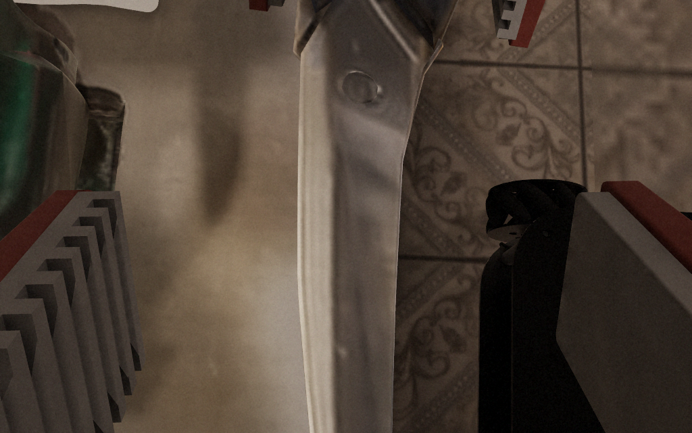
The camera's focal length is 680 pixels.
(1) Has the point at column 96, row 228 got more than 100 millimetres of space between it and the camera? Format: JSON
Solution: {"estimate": false}
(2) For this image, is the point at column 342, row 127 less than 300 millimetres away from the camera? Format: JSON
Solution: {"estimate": true}
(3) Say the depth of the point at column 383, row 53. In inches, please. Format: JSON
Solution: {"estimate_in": 5.6}
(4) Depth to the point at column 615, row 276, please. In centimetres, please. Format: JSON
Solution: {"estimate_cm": 5.9}
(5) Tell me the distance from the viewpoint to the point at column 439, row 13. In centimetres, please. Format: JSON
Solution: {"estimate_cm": 14.0}
